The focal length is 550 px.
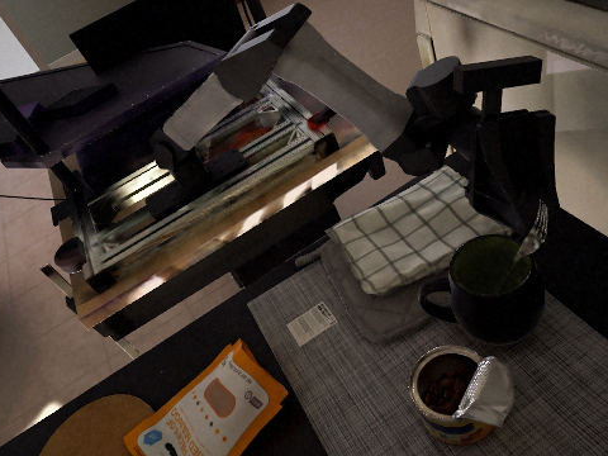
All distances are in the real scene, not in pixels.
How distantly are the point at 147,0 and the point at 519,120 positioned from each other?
3.090 feet

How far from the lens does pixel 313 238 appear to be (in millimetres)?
1772

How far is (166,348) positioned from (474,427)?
45.9 cm

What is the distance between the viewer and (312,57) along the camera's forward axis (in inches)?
26.86

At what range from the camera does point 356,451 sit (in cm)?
61.1

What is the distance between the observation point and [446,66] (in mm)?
638

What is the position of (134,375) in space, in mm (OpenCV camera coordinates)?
(-242, 212, 802)

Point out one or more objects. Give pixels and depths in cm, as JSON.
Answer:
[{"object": "orange snack pouch", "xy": [213, 395], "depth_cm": 68.0}, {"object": "fork", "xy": [530, 242], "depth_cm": 58.1}, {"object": "black mug", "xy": [488, 259], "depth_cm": 65.3}, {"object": "can", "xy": [455, 430], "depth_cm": 55.0}]

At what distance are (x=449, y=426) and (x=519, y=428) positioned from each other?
0.085m

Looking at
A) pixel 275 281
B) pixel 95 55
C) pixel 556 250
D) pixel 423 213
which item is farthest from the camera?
pixel 95 55

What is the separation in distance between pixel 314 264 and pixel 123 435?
0.346m

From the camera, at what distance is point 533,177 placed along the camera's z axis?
594 mm

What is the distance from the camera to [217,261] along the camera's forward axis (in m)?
1.021

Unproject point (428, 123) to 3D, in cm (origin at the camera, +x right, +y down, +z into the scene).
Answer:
(15.3, -12.8, 67.3)

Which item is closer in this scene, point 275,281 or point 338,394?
point 338,394

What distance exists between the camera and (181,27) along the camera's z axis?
1.307 meters

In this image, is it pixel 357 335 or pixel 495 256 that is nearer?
pixel 495 256

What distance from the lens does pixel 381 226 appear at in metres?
0.797
